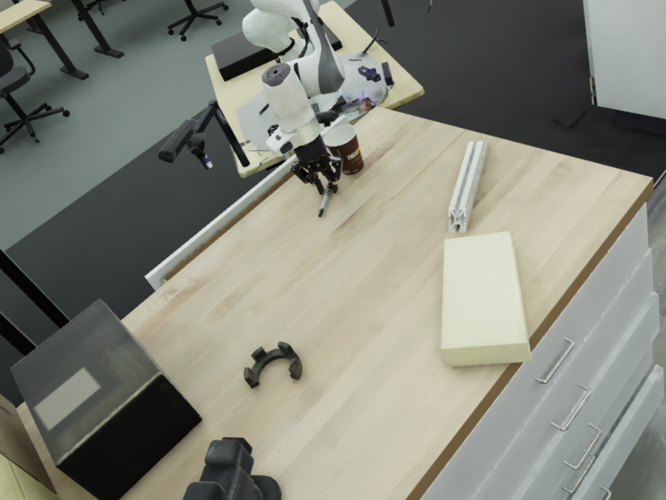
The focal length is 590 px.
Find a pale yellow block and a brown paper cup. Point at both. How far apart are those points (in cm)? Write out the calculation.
Pale yellow block: at (487, 311), depth ≈ 100.9 cm
Brown paper cup: at (339, 140), depth ≈ 155.0 cm
Gap in the image plane ≈ 41.9 cm
Depth gap = 155.0 − 100.9 = 54.1 cm
Total distance = √(gap in the image plane² + depth gap²) = √(41.9² + 54.1²) = 68.4 cm
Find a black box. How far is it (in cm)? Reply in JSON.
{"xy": [74, 379], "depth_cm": 106.4}
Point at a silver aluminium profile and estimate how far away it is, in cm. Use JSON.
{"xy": [457, 205], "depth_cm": 127.6}
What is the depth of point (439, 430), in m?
0.932
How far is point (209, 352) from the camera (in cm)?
121.8
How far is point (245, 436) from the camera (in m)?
1.038
